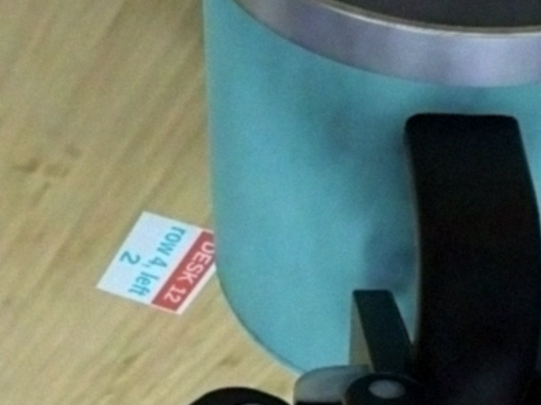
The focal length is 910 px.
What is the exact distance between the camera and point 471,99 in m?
0.14

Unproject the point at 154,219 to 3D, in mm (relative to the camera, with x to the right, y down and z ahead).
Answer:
(-41, 6, 323)

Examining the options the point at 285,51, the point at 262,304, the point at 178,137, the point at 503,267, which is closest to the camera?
the point at 503,267

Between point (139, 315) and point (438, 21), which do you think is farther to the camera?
point (139, 315)

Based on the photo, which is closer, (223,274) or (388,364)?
(388,364)

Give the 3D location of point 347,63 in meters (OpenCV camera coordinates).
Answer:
(0.012, -0.022, 0.141)

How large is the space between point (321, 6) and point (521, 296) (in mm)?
51

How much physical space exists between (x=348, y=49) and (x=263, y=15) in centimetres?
1.6

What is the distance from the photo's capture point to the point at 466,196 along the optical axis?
13.0cm

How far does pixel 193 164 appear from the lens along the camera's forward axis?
0.30 meters

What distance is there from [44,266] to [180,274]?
0.168 ft

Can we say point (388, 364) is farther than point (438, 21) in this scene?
No

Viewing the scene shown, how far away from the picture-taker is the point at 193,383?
0.41 metres

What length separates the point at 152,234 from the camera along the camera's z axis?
32.9cm

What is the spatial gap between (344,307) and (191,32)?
10.9 cm

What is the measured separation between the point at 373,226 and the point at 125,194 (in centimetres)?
16.3

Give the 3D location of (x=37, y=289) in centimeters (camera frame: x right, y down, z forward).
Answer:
(-9.1, 3.4, 35.6)

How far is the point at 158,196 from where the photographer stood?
314 mm

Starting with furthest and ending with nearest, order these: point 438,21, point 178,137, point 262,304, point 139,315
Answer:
point 139,315 > point 178,137 > point 438,21 > point 262,304

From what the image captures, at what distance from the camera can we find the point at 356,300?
0.16 metres

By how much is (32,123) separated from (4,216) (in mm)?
50

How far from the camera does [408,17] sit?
234 mm

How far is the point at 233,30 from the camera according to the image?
0.514ft
